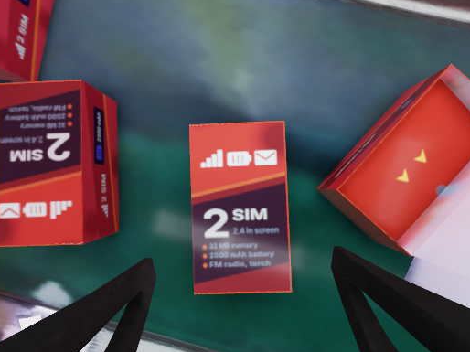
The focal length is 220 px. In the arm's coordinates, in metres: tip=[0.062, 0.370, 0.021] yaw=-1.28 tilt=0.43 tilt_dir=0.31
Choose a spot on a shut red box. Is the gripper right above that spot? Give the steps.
Shut red box: pixel (219, 163)
Going straight down, the gripper lands at: (243, 231)
Error right in the picture ≈ -0.017 m
Error up in the picture ≈ 0.057 m
Picture right, in the arm's axes = (cos(yaw), sin(yaw)) = (cos(-1.28), sin(-1.28)) = (0.287, -0.958)
Picture up, in the arm's axes = (-sin(yaw), cos(yaw)) = (0.958, 0.287)
Move = error right * picture right + error up * picture up = -0.017 * (0.287, -0.958) + 0.057 * (0.958, 0.287) = (0.050, 0.033) m
Goal = tip + move = (0.062, 0.370) + (0.050, 0.033) = (0.112, 0.403) m
Length of the move = sqrt(0.050^2 + 0.033^2) = 0.060 m
Lined up (within 0.02 m)? 0.060 >= 0.02, so no
